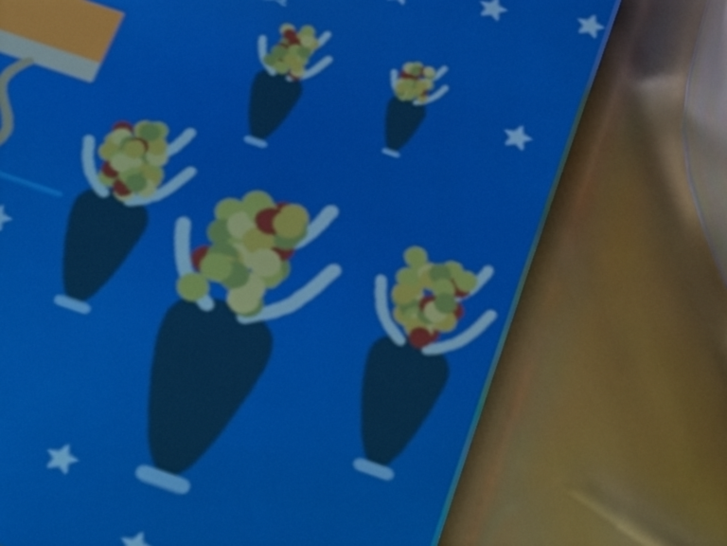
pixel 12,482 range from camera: 42.0 centimetres
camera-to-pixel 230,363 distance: 43.8 centimetres
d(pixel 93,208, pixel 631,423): 12.1 centimetres
